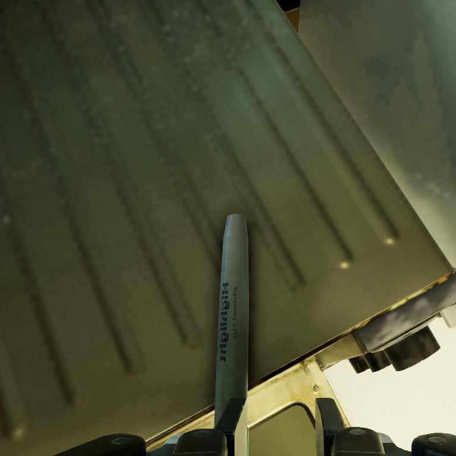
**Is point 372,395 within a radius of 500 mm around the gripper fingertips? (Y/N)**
Y

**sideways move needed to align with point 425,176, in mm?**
Right 120 mm

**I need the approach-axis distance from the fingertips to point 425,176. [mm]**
202 mm

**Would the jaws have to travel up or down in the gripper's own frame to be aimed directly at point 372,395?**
Down

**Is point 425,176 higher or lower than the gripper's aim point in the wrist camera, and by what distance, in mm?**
Up 141 mm

